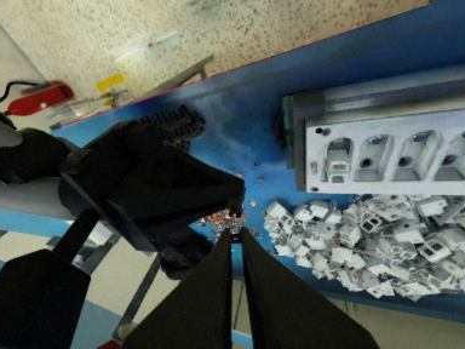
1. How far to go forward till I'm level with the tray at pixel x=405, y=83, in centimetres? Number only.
7.1
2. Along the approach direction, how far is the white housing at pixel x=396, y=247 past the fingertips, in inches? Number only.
4.2
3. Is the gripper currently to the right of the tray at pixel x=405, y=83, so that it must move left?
nope
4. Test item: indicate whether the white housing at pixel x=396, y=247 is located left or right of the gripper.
right
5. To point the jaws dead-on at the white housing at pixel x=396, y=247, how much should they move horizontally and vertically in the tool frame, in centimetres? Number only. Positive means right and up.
[22.9, -11.3]
